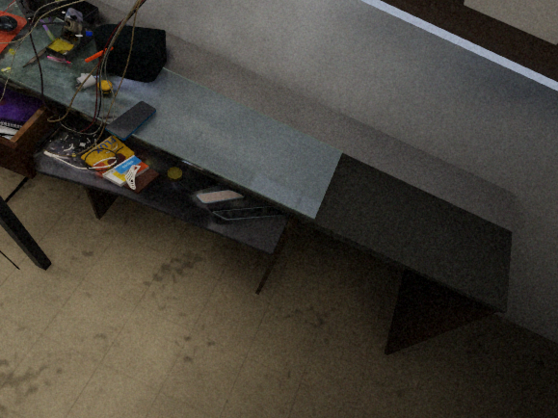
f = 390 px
Operator: Give the depth of the soldering iron stand at (72, 37) relative to the camera. Give it in centimetres. Roughly is fine. Just the number.
Robot: 130
Operator: How far from the camera would you say the yellow packet at (106, 144) is in centimetres? Roughly is fine. Just the number.
Robot: 126
Operator: How much is the distance from the point at (15, 143) to the yellow packet at (106, 144) in centimetres? Roughly is fine. Just the number.
Robot: 24
Operator: Distance of the blue-edged black smartphone at (141, 113) from camera < 290 centimeters?
Robot: yes
Operator: Report the depth value at the glossy black disc at (0, 23). Give it in centimetres. Roughly is fine. Just the number.
Robot: 126
